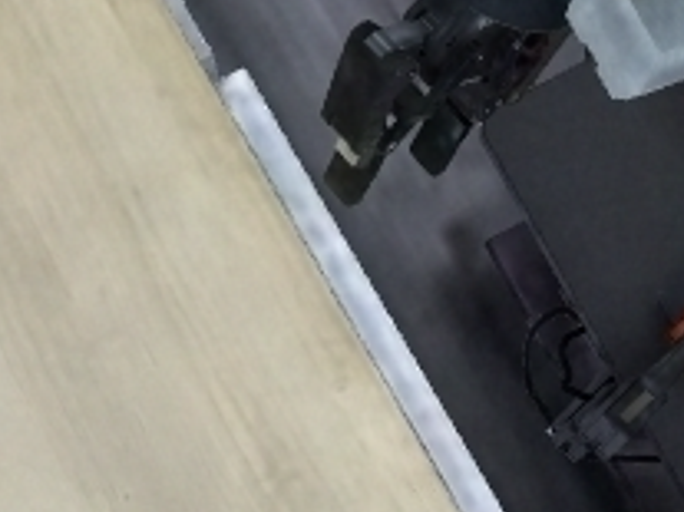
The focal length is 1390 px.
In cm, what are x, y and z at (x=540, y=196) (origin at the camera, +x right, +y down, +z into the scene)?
(11.4, -3.4, 80.9)

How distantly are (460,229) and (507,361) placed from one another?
0.152m

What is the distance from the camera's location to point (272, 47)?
1.568 metres

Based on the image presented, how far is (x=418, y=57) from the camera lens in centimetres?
60.8

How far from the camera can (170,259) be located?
2.190ft

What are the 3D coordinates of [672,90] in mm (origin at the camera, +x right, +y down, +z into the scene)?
(191, -96, 820)

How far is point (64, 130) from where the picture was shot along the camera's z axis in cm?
67.7

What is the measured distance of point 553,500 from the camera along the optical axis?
58.87 inches

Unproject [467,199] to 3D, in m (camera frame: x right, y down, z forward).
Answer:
(0.137, -0.062, 1.543)

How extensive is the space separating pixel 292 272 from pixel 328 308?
25 millimetres

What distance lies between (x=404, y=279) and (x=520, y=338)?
140 mm

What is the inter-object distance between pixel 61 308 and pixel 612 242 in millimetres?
324

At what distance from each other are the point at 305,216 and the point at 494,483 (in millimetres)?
837

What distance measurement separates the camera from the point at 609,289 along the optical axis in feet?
2.629

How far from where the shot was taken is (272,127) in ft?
2.398

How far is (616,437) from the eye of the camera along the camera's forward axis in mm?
745

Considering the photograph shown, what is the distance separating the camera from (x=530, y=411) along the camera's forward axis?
4.951 ft
